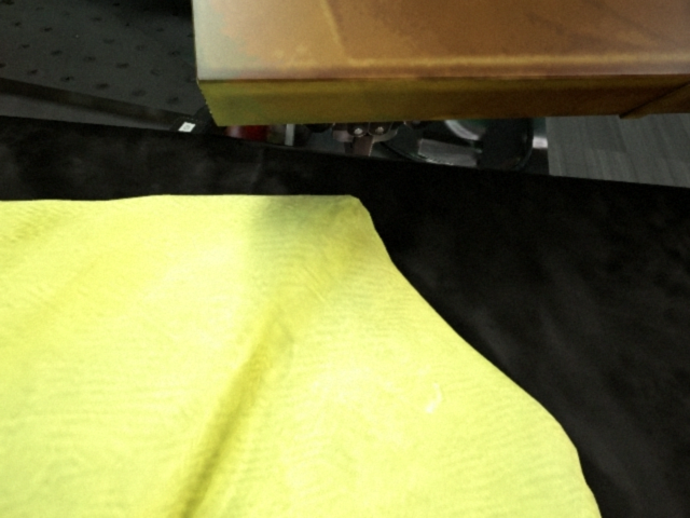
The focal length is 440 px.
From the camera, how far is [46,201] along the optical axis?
0.101 m

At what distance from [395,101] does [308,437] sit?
0.209 ft

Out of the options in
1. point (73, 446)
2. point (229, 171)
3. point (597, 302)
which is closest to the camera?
point (73, 446)

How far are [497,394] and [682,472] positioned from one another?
0.152 feet

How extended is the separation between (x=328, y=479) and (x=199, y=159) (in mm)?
116

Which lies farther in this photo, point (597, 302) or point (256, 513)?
point (597, 302)

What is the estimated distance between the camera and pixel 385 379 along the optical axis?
94 millimetres

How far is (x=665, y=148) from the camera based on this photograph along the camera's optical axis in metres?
1.593

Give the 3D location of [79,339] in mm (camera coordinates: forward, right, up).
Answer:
(75, -46, -14)

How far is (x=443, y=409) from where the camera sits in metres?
0.092

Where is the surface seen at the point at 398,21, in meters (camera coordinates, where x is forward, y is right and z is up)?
(0.066, 0.008, 0.036)

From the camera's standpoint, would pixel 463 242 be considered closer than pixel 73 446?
No

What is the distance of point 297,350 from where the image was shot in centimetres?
9.3

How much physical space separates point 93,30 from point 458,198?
325mm

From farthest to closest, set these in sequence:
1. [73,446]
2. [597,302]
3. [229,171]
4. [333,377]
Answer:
[229,171]
[597,302]
[333,377]
[73,446]

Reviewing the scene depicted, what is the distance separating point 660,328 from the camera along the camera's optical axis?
12.2 cm

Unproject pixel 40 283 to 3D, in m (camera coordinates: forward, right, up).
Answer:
(0.082, -0.057, -0.005)

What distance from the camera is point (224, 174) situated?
0.489 ft

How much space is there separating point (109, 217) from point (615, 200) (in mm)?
156

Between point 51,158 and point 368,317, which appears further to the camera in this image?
point 51,158

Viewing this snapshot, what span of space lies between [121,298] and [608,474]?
109 millimetres

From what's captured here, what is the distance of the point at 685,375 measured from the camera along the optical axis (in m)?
0.115

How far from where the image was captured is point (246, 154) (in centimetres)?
15.7
